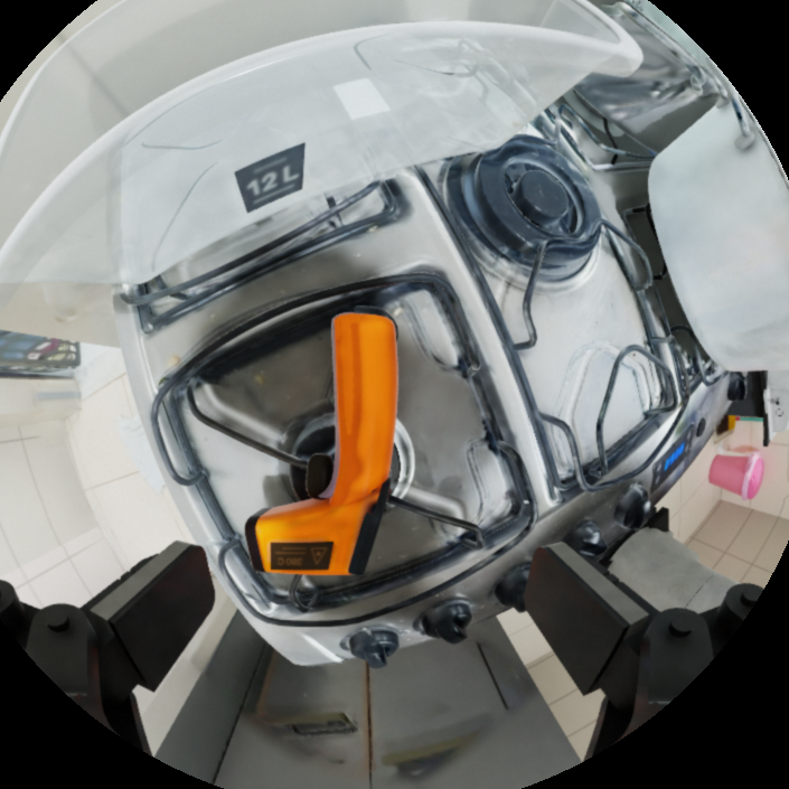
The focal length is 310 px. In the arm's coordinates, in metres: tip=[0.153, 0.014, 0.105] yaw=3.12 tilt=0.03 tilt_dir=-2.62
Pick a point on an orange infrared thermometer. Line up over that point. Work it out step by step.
Orange infrared thermometer: pixel (345, 547)
Going straight down, the gripper lands at: (367, 483)
Gap right in the picture ~ -0.011 m
Gap up in the picture ~ -0.034 m
Picture right, in the arm's axes = (cos(yaw), sin(yaw)) = (cos(3.12), sin(3.12)) = (-1.000, 0.022)
Picture up, in the arm's axes = (-sin(yaw), cos(yaw)) = (-0.022, -1.000)
Move = gap right * picture right + gap up * picture up = -0.011 * (-1.000, 0.022) + (-0.034) * (-0.022, -1.000) = (0.012, 0.034) m
New position = tip + move = (0.153, 0.014) + (0.012, 0.034) = (0.165, 0.048) m
Distance to move = sqrt(0.012**2 + 0.034**2) = 0.036 m
Lined up already (within 0.02 m)? 0.036 >= 0.02, so no
